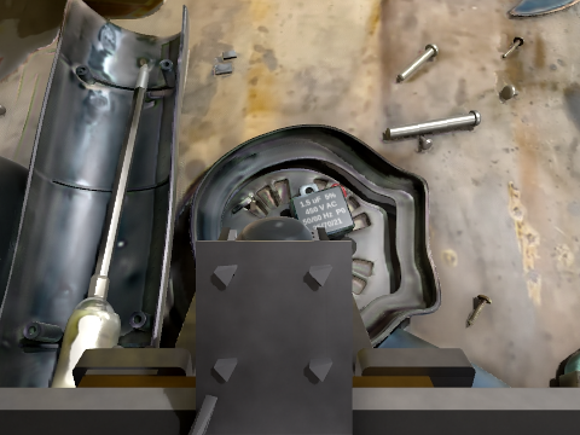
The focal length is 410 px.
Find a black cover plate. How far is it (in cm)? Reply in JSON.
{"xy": [208, 222], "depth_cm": 21.0}
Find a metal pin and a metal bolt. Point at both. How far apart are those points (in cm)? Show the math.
Metal pin: at (424, 126), depth ≈ 24.0 cm
Metal bolt: at (434, 51), depth ≈ 26.1 cm
Gap across the image ≈ 5.4 cm
Depth gap = 26.1 - 24.0 = 2.1 cm
Total distance = sqrt(gap across the image^2 + depth gap^2) = sqrt(5.4^2 + 2.1^2) = 5.8 cm
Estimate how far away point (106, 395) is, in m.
0.082
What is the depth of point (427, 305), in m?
0.192
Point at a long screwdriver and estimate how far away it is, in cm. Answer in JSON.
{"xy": [86, 326], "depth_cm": 17.6}
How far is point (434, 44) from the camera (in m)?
0.260
